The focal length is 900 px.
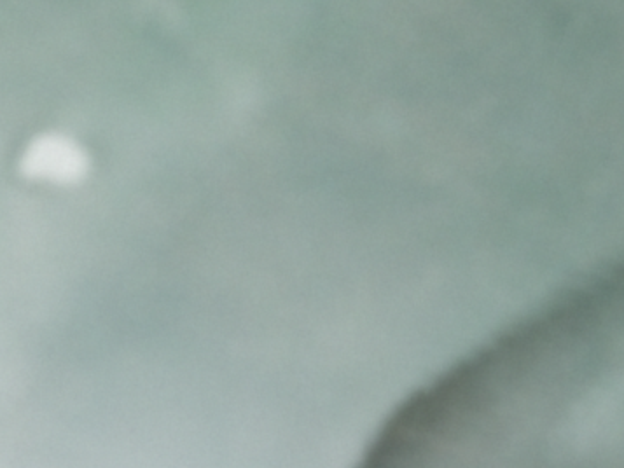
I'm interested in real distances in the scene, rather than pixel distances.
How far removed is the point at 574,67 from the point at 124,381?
0.064 metres

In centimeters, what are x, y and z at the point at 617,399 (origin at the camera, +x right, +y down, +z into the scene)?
(3.5, 1.9, 10.2)

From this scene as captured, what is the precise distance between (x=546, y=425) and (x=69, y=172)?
6.3 centimetres

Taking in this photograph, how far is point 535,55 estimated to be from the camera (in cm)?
10.3

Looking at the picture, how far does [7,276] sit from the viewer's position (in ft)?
0.354

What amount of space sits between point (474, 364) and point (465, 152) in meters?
0.024

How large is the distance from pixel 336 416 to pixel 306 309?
0.51 inches

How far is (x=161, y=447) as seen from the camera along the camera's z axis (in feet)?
0.350

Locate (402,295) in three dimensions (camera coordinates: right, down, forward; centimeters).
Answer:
(1.1, 0.7, 10.4)

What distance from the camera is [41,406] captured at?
0.108 meters

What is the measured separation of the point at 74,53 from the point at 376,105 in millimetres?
36

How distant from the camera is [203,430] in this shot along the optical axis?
10.6cm

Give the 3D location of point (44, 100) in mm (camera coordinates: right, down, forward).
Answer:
(-31, -16, 107)

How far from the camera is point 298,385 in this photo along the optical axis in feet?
0.346

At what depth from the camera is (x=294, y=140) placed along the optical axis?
10.5 cm

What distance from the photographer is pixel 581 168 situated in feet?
0.336

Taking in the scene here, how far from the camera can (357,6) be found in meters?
0.104

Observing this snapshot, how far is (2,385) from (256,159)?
4.0 cm
